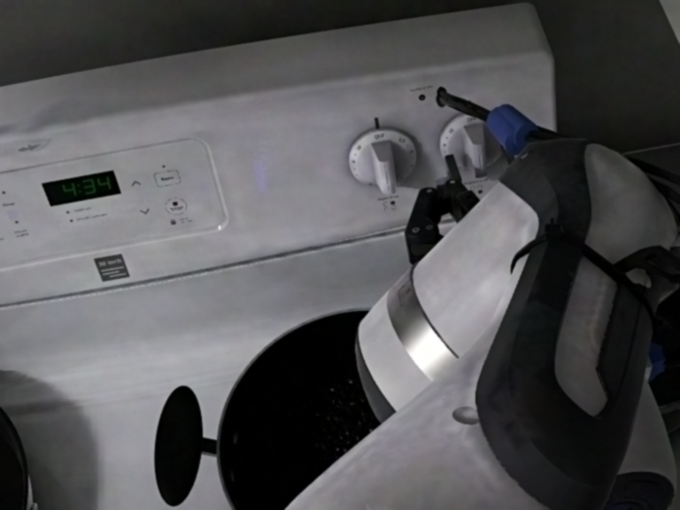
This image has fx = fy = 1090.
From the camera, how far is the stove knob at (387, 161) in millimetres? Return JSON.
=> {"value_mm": 824}
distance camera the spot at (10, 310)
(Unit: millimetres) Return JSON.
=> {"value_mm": 957}
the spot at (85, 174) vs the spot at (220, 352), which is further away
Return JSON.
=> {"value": "spot at (220, 352)"}
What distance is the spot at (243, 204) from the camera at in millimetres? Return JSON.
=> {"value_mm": 874}
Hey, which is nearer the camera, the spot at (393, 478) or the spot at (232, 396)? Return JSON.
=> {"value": "spot at (393, 478)"}
